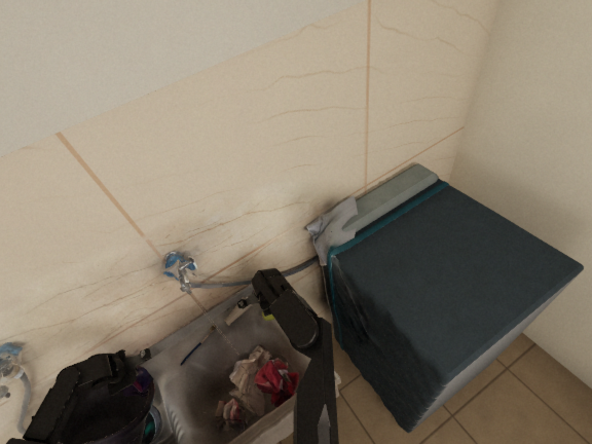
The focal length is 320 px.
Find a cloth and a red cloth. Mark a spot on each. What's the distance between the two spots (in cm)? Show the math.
Cloth: pixel (237, 417), depth ≈ 113.7 cm
Red cloth: pixel (274, 384), depth ≈ 116.8 cm
Offset across the image ≈ 16.8 cm
Depth offset = 116.8 − 113.7 = 3.1 cm
Total distance = √(offset across the image² + depth offset²) = √(16.8² + 3.1²) = 17.1 cm
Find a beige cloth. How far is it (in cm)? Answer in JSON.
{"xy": [259, 356], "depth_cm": 127.8}
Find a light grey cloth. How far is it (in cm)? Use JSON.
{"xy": [321, 250], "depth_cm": 128.5}
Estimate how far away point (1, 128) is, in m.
0.609
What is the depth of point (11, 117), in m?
0.607
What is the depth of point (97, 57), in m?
0.620
